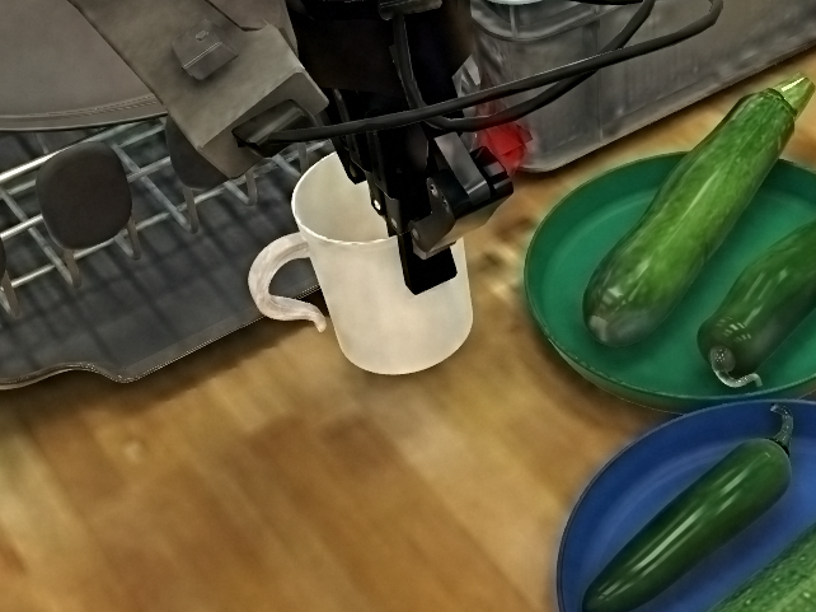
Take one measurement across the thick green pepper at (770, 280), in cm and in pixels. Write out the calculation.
Real span: about 3.8 cm
Edge pixels: (748, 264), (811, 312)
Span in the image = sqrt((811 - 748)^2 + (312 - 264)^2) = 79 px
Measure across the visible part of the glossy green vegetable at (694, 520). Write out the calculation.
Real span: about 2.8 cm
Edge pixels: (673, 498), (720, 548)
Span in the image = sqrt((720 - 673)^2 + (548 - 498)^2) = 69 px
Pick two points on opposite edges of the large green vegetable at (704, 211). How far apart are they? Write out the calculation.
Real span: about 4.2 cm
Edge pixels: (664, 179), (730, 231)
Span in the image = sqrt((730 - 664)^2 + (231 - 179)^2) = 84 px
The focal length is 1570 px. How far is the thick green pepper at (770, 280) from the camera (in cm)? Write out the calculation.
Distance from the camera = focal length * real span / span in the image = 1570 * 3.8 / 79 = 75.5 cm
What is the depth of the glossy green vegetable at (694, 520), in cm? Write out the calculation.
Distance from the camera = focal length * real span / span in the image = 1570 * 2.8 / 69 = 63.7 cm
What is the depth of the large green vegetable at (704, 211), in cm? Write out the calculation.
Distance from the camera = focal length * real span / span in the image = 1570 * 4.2 / 84 = 78.5 cm
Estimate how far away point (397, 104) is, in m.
0.585
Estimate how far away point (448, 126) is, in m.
0.506
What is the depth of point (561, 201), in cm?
82.0
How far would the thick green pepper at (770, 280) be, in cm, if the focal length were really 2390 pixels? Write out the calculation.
Distance from the camera = focal length * real span / span in the image = 2390 * 3.8 / 79 = 115.0 cm
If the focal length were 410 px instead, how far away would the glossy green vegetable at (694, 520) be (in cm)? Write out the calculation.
Distance from the camera = focal length * real span / span in the image = 410 * 2.8 / 69 = 16.6 cm
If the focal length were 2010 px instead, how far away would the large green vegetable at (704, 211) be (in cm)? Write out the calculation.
Distance from the camera = focal length * real span / span in the image = 2010 * 4.2 / 84 = 100.5 cm
